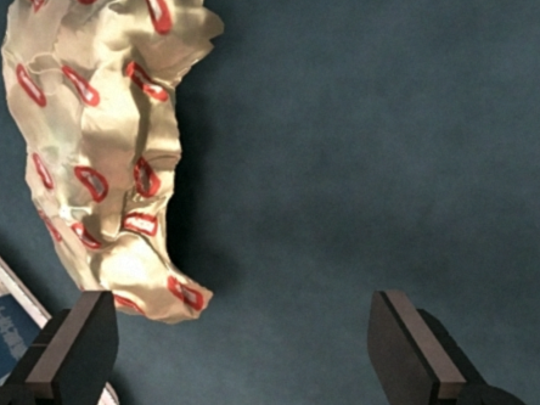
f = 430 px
- Can you tell how far the snack package @ (91,162) is from the camera, in cm? Round it.
- 16 cm
- Estimate how far from the lens the point at (51,176) is. Report lengths in cm. Round it.
- 17 cm
- Which one is more distant from the lens: the point at (198,197) or the point at (48,341)?
- the point at (198,197)
- What's the camera's distance to the point at (121,24), in cm? Round it.
- 15 cm
- between the point at (151,274) and the point at (432,388) which is further from camera
- the point at (151,274)
- What's the depth of the point at (358,157) in this frame, in cm? Round it.
- 17 cm
